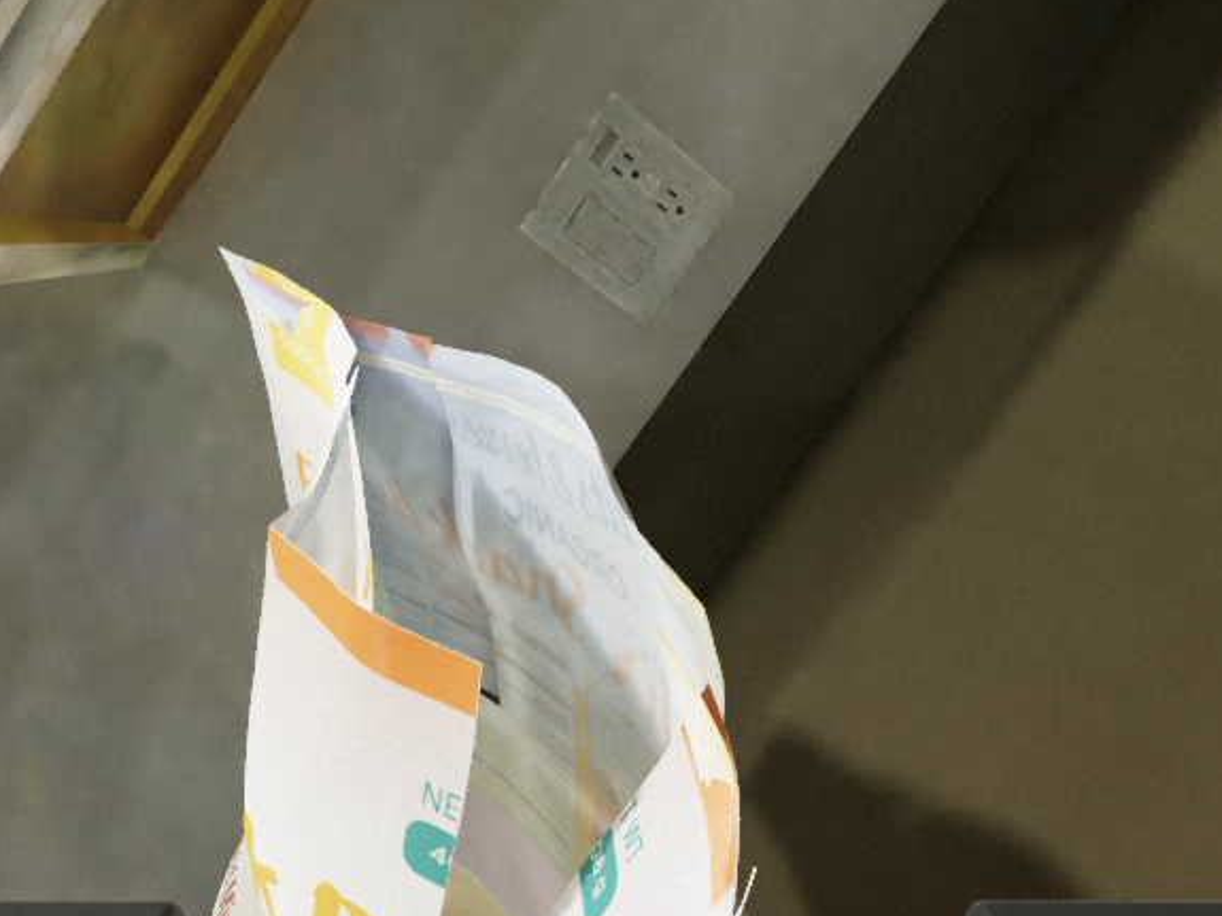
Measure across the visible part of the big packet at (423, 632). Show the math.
Actual size ~ 6.9 cm
Endpoints: (259, 628), (713, 640)
Size in the image = sqrt((713 - 259)**2 + (640 - 628)**2) = 454 px
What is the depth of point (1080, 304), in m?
0.499
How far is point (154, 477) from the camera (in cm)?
58.8
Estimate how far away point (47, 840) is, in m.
0.637
